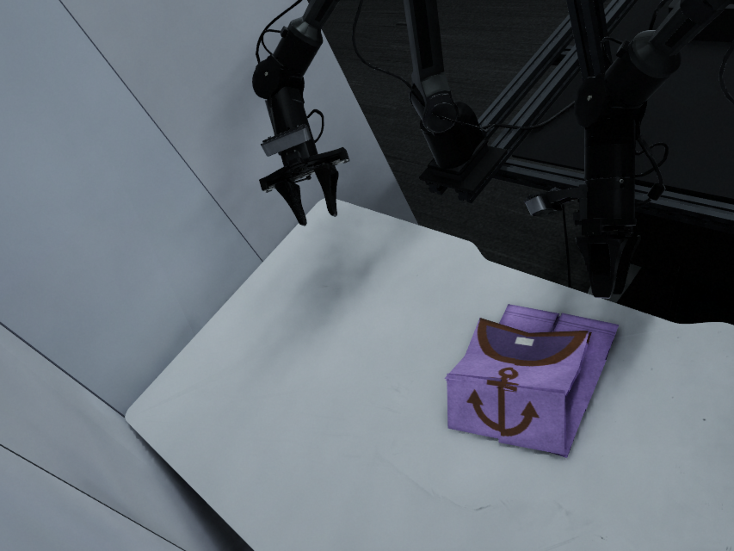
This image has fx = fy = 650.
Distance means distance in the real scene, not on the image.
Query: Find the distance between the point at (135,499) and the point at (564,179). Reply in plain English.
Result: roughly 0.849 metres
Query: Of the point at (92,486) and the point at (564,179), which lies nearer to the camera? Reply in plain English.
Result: Closer: the point at (92,486)
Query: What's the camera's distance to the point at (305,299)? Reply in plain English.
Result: Somewhere near 1.191 metres.
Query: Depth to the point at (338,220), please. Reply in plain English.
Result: Maybe 1.302 metres.
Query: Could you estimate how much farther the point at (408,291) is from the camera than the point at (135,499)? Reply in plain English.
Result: 0.243 metres more distance.
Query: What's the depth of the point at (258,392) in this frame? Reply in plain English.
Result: Approximately 1.090 metres.
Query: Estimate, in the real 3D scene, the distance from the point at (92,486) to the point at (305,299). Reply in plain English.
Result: They're about 0.521 metres apart.
